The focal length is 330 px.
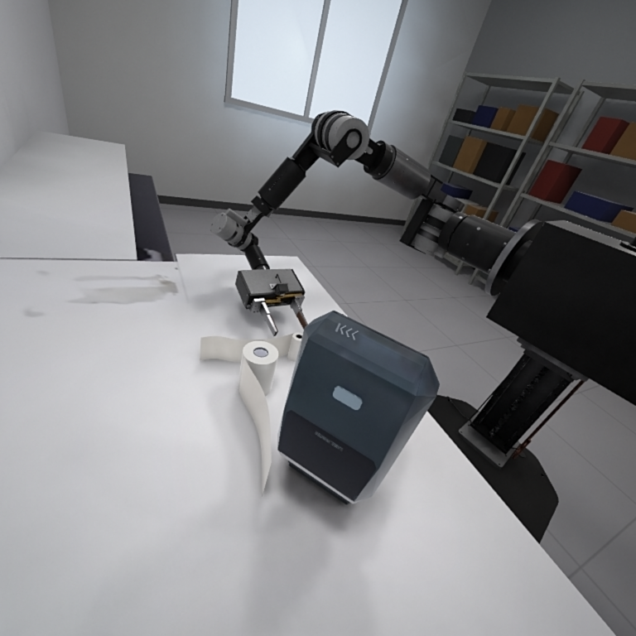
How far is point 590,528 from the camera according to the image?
4.468 ft

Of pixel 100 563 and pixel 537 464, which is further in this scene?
pixel 537 464

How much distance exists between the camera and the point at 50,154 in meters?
1.461

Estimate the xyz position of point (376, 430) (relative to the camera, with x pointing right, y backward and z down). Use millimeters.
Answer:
(55, -307, 106)

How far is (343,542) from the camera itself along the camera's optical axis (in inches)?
16.92

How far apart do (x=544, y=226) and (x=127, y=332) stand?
2.945ft

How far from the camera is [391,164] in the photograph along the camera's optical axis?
778 mm

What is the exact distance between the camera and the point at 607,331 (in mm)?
657

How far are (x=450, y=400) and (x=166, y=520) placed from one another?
1189 mm

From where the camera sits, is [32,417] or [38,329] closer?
[32,417]

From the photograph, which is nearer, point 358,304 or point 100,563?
point 100,563

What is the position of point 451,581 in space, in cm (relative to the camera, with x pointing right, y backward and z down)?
(17.3, -42.1, 34.1)

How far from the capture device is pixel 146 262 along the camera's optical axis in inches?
35.06

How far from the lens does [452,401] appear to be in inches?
52.98

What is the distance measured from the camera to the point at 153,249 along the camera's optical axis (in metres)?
1.211

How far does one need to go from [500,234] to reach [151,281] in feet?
2.884

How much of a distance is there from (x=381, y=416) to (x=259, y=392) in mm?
265

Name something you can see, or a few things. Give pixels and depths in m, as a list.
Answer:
- large white label roll (265,363): 0.549 m
